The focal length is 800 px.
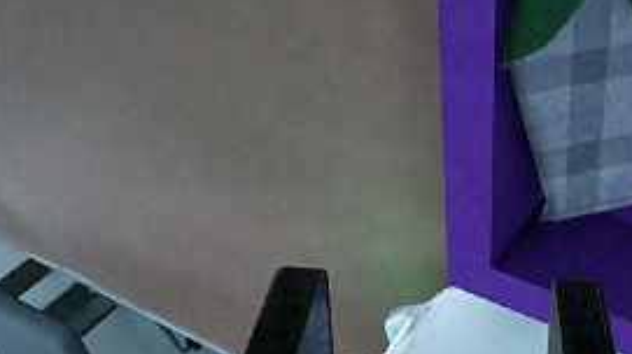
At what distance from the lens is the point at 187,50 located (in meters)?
0.485

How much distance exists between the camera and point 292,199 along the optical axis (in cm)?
50.9

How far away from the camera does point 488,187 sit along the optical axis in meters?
0.309

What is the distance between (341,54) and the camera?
40.8 centimetres

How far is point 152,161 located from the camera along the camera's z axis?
586 mm

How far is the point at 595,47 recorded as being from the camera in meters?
0.276

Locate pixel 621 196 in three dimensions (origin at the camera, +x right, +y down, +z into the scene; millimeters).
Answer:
(125, 7, 316)

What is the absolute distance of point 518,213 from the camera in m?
0.345

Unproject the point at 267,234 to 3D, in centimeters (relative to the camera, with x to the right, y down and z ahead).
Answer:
(-3.1, 3.9, 55.2)

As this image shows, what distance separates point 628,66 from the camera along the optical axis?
0.281m

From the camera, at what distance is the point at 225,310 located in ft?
2.168

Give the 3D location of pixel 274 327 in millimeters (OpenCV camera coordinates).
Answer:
(-5, 20, 107)
